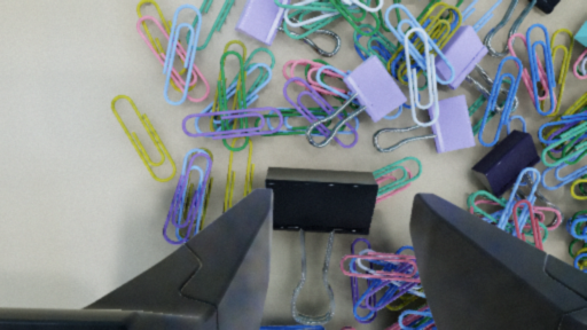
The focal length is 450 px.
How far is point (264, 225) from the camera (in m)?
0.085
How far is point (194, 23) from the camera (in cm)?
13.0
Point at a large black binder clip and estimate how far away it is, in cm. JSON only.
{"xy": [342, 199], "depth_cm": 12.8}
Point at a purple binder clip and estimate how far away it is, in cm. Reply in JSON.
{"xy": [455, 135], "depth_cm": 13.8}
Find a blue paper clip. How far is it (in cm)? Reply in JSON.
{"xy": [399, 6], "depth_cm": 12.8}
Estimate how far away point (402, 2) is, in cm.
13.9
